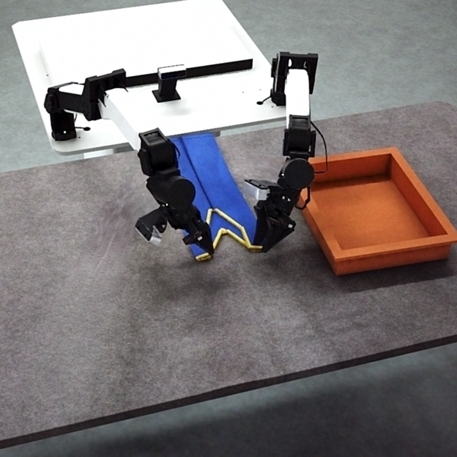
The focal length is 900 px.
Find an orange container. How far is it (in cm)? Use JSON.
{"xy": [369, 218], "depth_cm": 202.9}
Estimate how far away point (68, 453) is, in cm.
244.4
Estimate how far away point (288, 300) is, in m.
1.83
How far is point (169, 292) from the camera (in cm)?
184.7
